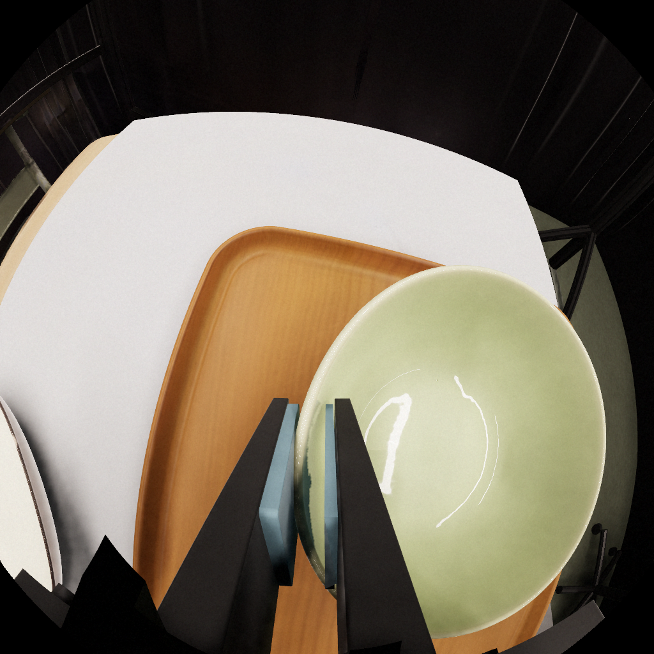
Out of point (403, 71) and point (418, 563), which one is the farther away? Format: JSON
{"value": "point (403, 71)"}

Between point (247, 370) and point (418, 563), what's the distance (mm)? Format: JSON
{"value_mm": 119}

Find how much deeper point (247, 370) is than point (437, 437) in this image. I need it in mm. Format: JSON
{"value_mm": 20}

Can you measure point (437, 437) to point (193, 536) (mm)? Format: JSON
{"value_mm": 130}

does point (193, 536) sit closer to the lens than point (274, 239) does
Format: JSON
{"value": true}

How far is point (168, 563) from where the picture was taken (mm)? Format: JSON
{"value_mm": 90}

Give an estimate of the distance between point (403, 71) and point (274, 239). I need it in mm. Format: JSON
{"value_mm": 1227}

